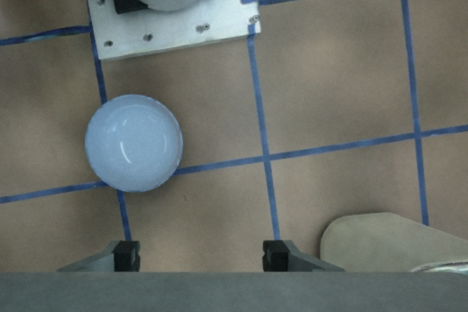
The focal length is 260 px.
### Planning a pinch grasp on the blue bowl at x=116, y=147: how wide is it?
Approximately 13.5 centimeters.

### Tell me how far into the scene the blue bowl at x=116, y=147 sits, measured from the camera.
Roughly 40.4 centimeters from the viewpoint.

